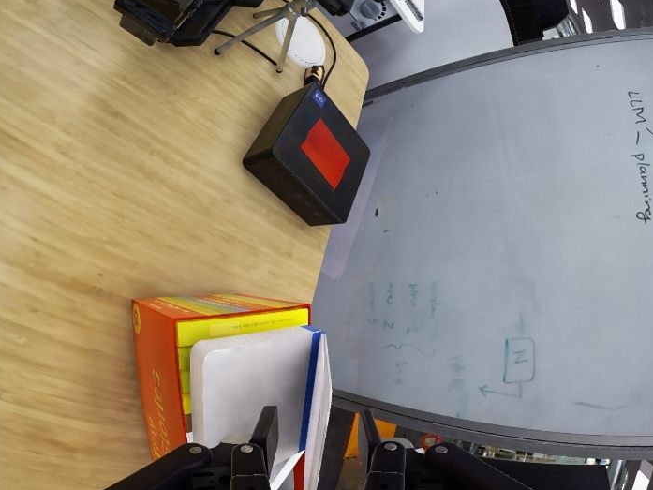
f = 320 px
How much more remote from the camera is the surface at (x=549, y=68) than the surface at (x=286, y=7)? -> 0.409 m.
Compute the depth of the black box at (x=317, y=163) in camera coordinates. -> 0.308 m.
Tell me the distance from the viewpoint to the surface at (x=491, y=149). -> 0.743 m.
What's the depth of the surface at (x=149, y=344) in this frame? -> 0.185 m.
